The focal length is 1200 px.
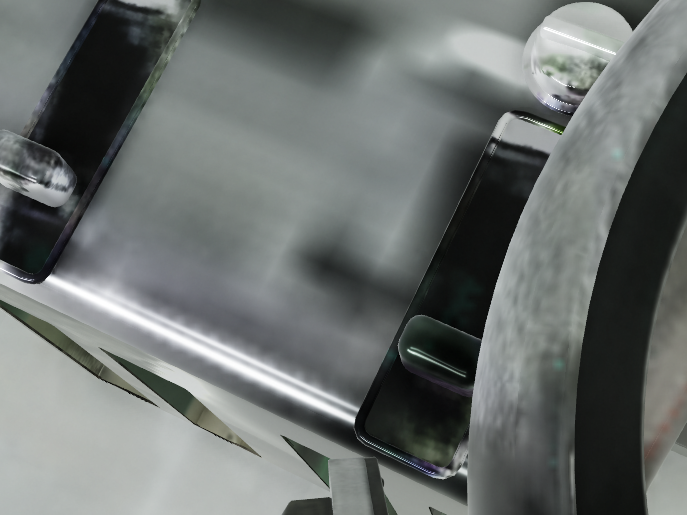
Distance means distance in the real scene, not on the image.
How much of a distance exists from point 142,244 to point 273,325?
44 millimetres

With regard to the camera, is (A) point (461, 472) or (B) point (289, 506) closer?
(B) point (289, 506)

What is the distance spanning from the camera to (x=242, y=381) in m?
0.31

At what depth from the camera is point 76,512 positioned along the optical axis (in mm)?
545

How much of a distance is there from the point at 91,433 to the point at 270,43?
0.910 feet

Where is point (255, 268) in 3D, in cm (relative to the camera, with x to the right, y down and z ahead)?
(-2.3, 0.3, 31.8)

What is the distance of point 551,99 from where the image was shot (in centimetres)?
32.1

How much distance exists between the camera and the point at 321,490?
1.756ft

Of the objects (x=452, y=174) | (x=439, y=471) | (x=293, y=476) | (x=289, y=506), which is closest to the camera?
(x=289, y=506)

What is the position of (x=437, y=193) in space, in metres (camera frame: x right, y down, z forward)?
(0.025, -0.017, 0.319)

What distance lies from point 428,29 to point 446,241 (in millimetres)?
63

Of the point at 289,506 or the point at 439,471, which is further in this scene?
the point at 439,471

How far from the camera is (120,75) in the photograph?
0.34 meters

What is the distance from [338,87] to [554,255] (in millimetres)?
185

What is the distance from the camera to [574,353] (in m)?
0.15

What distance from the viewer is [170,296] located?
31.9 centimetres

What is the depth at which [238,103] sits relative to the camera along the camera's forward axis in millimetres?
334
